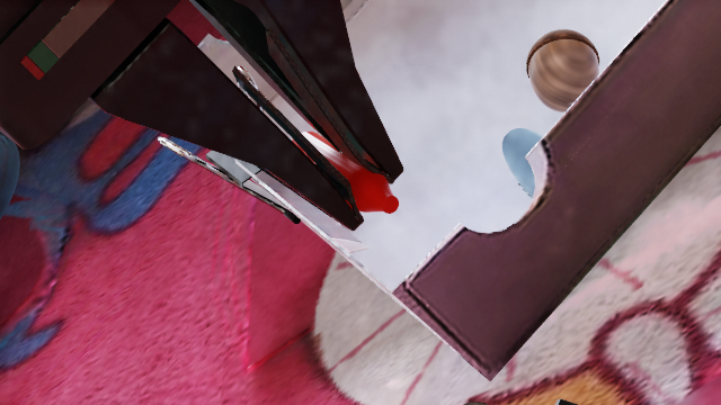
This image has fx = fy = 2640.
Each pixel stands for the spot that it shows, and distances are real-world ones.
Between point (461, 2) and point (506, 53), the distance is 44 millimeters.
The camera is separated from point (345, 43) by 512 millimeters.
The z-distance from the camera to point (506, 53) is 710 millimeters.
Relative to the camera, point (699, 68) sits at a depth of 609 millimeters.
